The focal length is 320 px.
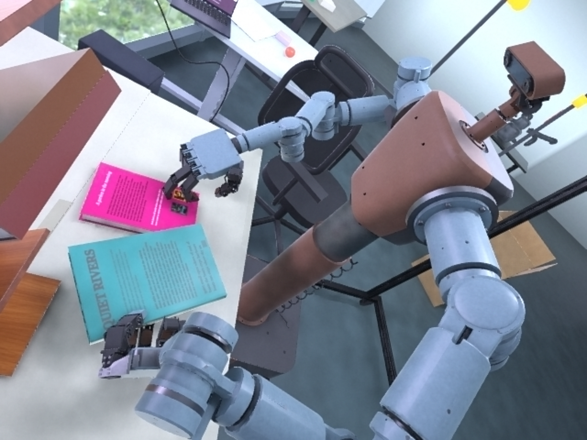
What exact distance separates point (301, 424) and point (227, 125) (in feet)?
7.400

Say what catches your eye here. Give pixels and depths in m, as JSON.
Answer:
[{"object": "papers", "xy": [250, 19], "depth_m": 1.697}, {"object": "teal book", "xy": [188, 267], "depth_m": 0.645}, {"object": "shelved red book", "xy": [82, 128], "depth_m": 0.330}]

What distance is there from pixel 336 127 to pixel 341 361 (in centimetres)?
138.3

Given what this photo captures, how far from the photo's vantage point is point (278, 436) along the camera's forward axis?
34.6 cm

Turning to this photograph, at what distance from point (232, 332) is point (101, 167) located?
590 millimetres

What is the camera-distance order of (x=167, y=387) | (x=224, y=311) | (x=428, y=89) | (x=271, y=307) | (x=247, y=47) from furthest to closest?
(x=247, y=47) → (x=271, y=307) → (x=428, y=89) → (x=224, y=311) → (x=167, y=387)

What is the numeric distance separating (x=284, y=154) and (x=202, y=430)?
671mm

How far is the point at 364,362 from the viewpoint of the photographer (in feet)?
6.403

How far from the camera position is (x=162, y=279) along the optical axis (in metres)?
0.609

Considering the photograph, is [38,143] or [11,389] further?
[11,389]

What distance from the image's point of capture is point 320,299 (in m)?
2.022

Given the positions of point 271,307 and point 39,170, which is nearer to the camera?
point 39,170

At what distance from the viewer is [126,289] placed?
56.8cm

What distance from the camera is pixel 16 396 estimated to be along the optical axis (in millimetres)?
493

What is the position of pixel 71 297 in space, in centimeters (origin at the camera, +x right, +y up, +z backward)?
(-41.5, -14.5, -59.9)

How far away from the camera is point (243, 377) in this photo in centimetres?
34.9

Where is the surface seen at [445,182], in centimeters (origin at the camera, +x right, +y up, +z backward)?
(28.8, 7.0, -60.9)

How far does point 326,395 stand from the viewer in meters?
1.692
